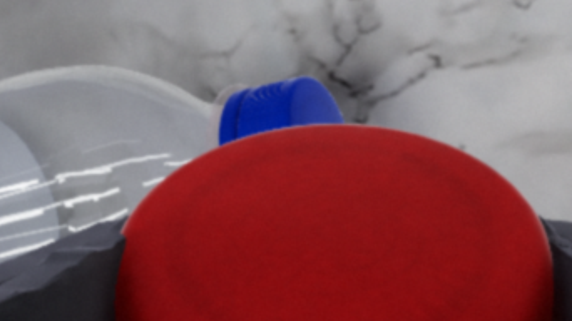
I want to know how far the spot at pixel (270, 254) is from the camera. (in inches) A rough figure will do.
3 in.
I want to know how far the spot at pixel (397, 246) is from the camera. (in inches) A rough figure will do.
3 in.
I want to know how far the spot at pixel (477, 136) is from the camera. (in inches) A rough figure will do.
10 in.
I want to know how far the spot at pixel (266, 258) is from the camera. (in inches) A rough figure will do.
3 in.
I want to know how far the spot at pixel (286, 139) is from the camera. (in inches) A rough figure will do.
4 in.
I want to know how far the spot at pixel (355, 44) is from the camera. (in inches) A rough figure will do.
10 in.
